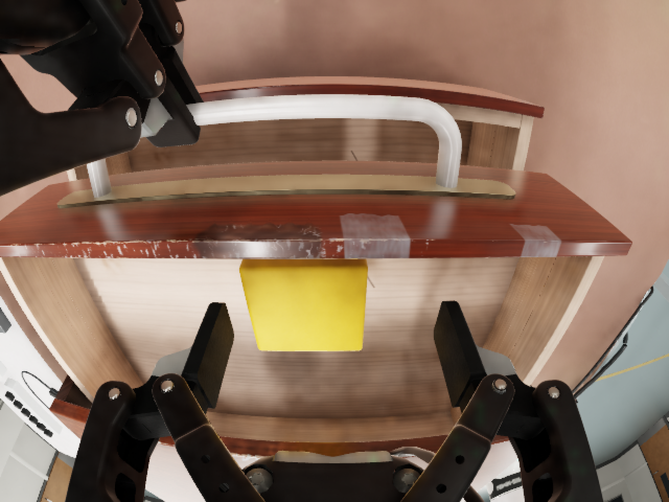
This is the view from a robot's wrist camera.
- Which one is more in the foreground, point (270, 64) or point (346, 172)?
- Should be point (346, 172).
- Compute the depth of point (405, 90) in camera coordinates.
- The depth is 151 mm.
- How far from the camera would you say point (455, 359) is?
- It's about 105 mm away.
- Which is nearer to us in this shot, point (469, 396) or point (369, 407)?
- Should be point (469, 396).
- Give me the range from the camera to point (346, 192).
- Roughly 122 mm.
